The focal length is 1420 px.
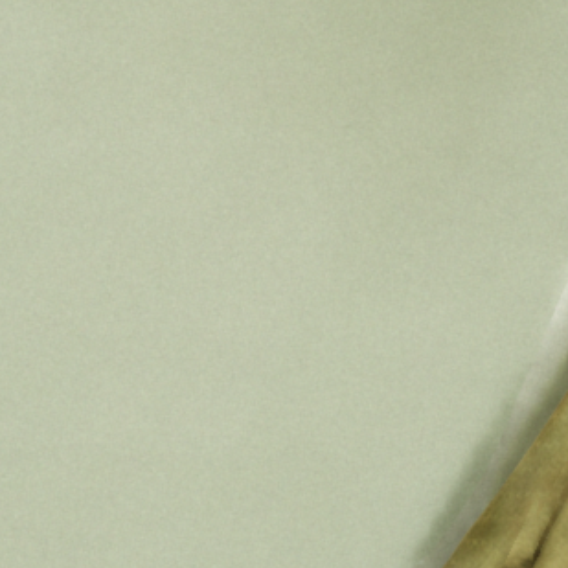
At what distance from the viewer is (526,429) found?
0.265 metres

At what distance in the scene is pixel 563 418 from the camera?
0.774 ft

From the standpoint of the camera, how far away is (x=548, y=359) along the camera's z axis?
0.263 metres

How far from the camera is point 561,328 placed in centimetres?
26.2
